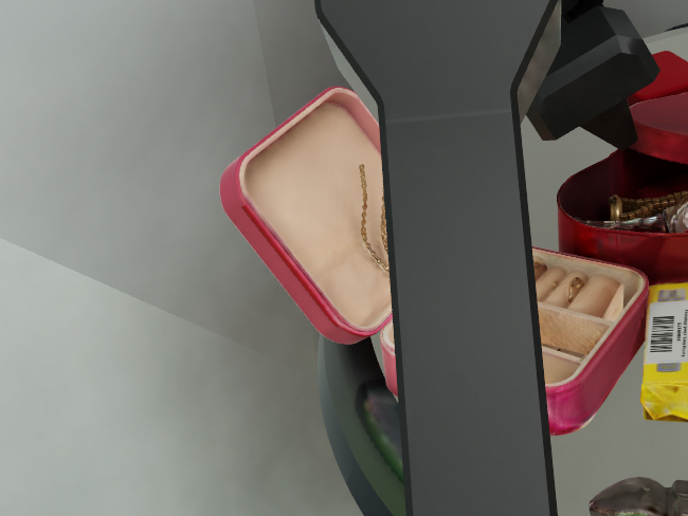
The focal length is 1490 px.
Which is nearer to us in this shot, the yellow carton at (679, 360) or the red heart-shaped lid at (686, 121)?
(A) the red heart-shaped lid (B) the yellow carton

(B)

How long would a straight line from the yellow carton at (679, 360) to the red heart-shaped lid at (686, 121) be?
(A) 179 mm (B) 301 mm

(A)

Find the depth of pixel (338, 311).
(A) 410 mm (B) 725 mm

(B)

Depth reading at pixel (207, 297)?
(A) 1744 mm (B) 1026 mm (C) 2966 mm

(B)

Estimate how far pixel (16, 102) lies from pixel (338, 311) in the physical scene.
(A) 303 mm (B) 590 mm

(A)

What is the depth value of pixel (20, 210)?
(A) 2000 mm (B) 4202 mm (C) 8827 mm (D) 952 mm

(D)

